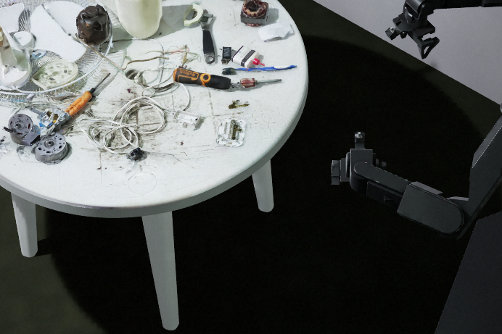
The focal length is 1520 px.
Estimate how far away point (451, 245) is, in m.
5.115
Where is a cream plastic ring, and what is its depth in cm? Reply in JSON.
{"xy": [196, 20], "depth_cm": 472.8}
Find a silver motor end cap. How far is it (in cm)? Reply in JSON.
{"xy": [48, 147], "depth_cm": 436.3}
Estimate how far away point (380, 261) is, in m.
5.074
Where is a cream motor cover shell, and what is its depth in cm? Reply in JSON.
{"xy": [141, 24], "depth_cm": 464.8}
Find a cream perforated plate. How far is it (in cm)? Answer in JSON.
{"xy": [39, 75], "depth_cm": 453.6}
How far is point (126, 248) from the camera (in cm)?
513.1
